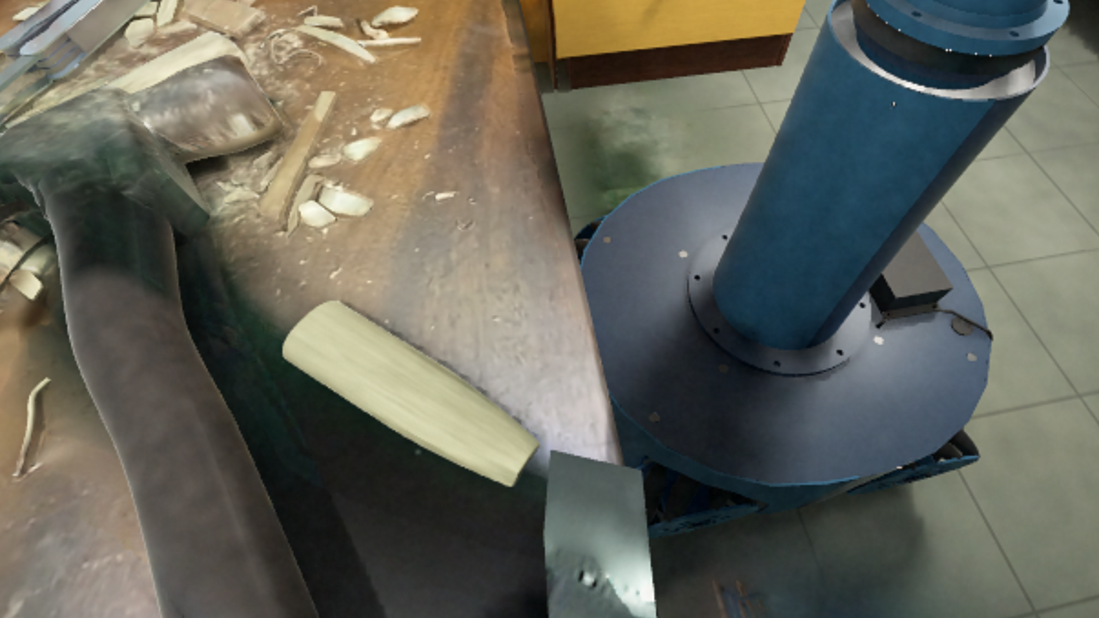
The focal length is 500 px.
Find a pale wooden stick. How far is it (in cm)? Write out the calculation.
Pixel: (387, 381)
Edge pixels: (390, 428), (433, 359)
Size in pixels = √((433 − 390)² + (428 − 359)²) = 81 px
True size ≈ 2.5 cm
Depth = focal length × true size ÷ size in pixels = 500 × 2.5 ÷ 81 = 15.4 cm
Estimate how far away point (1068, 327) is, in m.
1.02
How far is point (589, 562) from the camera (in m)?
0.11
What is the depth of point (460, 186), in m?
0.21
